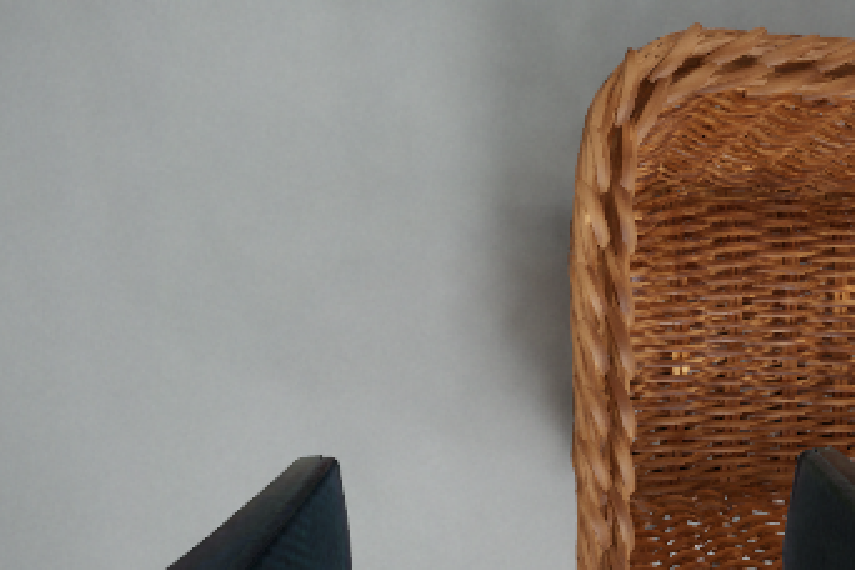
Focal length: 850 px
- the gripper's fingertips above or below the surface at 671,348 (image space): below
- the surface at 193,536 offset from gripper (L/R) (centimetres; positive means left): 11.8
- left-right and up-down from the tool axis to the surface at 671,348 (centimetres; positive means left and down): (-4.1, 5.5)
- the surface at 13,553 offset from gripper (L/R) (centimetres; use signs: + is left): 16.7
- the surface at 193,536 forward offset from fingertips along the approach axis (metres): 0.123
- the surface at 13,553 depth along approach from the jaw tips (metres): 0.107
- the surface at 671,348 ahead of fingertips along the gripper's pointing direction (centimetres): 17.2
